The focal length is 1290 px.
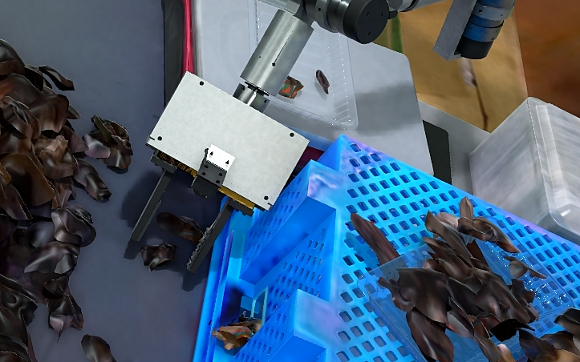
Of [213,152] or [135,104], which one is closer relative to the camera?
[213,152]

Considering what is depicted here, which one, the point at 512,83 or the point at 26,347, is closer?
the point at 26,347

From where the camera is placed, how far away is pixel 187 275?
4.372 feet

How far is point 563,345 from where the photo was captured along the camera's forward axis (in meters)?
1.237

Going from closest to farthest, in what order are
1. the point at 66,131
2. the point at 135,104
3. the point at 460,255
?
1. the point at 460,255
2. the point at 66,131
3. the point at 135,104

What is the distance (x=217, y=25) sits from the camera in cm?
147.5

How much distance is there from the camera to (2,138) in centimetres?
125.6

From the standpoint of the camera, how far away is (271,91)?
1.289m

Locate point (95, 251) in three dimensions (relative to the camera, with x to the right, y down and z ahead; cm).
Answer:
(-19.5, 7.1, 129.2)

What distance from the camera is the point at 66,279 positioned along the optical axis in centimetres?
123.9

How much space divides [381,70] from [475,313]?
0.469 m

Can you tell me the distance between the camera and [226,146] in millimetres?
1284

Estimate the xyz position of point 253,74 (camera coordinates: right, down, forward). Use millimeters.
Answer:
(-37, -107, 1284)

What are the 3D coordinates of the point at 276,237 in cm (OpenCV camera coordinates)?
(-1.4, 5.6, 127.9)

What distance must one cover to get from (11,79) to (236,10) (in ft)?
1.055

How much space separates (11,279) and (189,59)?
0.356 m

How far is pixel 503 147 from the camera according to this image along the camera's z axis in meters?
1.676

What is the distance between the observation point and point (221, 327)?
1.256 m

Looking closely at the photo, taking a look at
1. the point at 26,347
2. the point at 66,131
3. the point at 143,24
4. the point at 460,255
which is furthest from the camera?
the point at 143,24

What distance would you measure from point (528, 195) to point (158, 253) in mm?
500

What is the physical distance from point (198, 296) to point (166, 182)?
0.125 metres

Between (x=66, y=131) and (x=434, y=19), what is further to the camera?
(x=434, y=19)

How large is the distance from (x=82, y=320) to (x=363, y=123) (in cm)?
43.1
